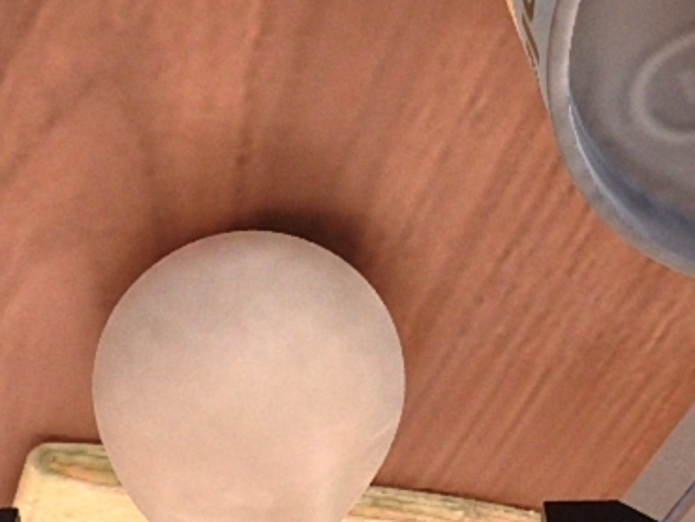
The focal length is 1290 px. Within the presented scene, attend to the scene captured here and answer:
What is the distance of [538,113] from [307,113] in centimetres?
3.4

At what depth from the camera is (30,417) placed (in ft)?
0.734

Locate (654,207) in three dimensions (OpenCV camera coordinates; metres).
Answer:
(0.033, -0.006, 0.139)

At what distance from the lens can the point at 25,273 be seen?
0.663 ft

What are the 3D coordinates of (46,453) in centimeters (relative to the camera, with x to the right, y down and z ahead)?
(-5.3, 3.4, 22.5)

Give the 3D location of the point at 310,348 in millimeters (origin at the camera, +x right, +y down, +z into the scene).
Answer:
(-5, 12, 175)

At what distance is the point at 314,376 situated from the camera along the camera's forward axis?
17.6 cm

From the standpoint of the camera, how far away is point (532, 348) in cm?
22.4

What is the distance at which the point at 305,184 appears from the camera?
7.71 inches

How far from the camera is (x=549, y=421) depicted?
0.778ft

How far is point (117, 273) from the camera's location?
204mm

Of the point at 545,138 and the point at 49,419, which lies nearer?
the point at 545,138

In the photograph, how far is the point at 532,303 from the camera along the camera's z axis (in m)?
0.217

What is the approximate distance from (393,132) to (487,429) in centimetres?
7.0

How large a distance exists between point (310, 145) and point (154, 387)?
0.140 feet

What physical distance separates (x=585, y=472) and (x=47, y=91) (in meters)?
0.127

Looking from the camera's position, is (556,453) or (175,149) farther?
(556,453)

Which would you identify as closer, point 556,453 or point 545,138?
point 545,138

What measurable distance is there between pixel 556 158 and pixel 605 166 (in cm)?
6.3

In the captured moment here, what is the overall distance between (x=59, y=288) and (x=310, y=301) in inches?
1.96

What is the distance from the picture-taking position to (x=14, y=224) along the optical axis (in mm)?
195
